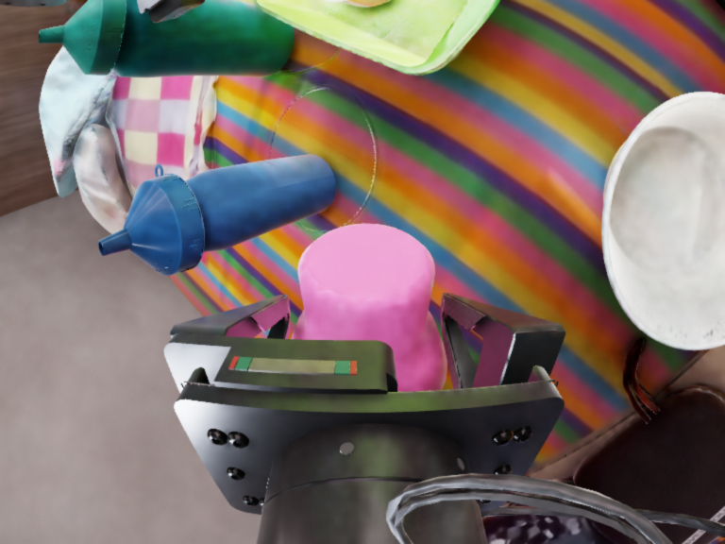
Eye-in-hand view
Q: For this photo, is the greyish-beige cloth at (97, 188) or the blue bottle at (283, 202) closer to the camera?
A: blue bottle
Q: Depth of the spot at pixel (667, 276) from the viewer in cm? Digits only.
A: 20.6
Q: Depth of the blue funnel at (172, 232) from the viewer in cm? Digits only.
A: 21.5
